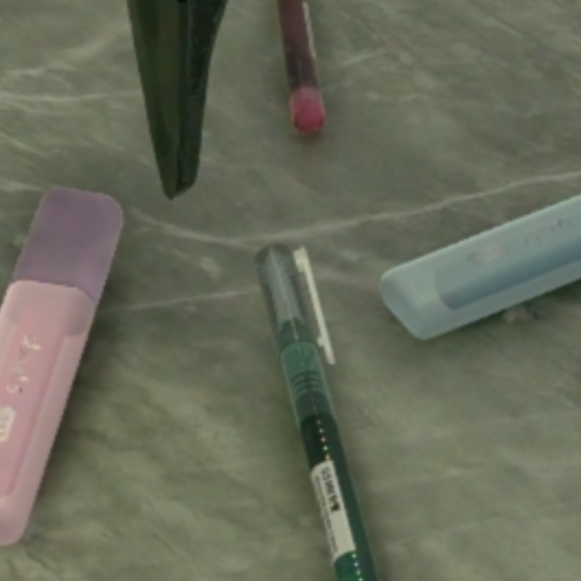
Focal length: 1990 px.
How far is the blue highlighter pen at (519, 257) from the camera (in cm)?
57.6
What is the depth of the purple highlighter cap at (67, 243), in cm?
54.9
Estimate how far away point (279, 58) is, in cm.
63.8
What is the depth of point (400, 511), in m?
0.498
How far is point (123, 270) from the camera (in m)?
0.560
